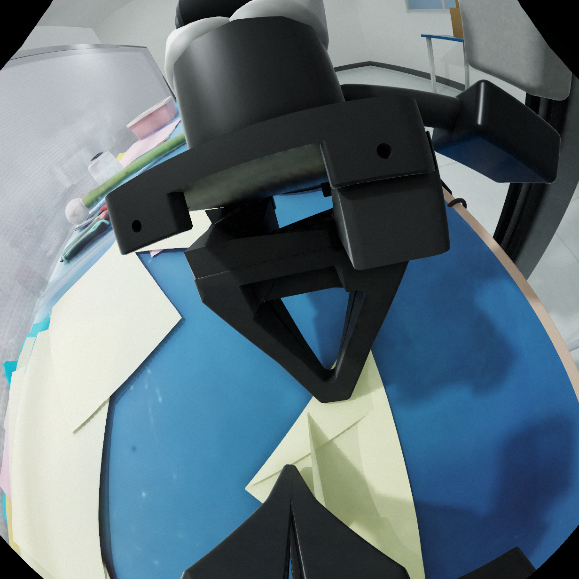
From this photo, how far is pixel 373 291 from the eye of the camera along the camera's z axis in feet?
0.245

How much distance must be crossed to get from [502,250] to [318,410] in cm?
15.3

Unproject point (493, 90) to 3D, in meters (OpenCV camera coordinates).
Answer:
(0.064, -0.062, 0.044)

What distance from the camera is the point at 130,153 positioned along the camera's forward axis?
651 mm

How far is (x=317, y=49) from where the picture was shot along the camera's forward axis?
0.174ft

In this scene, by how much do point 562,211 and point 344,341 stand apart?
58.9cm

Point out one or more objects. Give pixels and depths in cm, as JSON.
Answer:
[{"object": "pink basket", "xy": [153, 121], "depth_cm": 77.1}, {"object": "white ball", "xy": [73, 212], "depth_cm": 39.3}]

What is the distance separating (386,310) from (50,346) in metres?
0.342

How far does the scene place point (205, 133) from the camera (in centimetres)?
5.8

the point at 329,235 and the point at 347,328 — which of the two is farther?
the point at 347,328

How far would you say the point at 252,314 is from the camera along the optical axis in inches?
3.23

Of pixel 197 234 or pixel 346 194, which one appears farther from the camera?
pixel 197 234

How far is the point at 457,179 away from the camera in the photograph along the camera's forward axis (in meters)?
1.188

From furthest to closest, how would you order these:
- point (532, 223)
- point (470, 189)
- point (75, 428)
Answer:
point (470, 189), point (532, 223), point (75, 428)

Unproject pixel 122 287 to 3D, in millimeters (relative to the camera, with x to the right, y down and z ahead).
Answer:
(-162, -3, 214)

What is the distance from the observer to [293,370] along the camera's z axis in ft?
0.332

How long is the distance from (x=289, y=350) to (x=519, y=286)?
0.143m

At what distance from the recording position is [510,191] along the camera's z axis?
37.0 cm
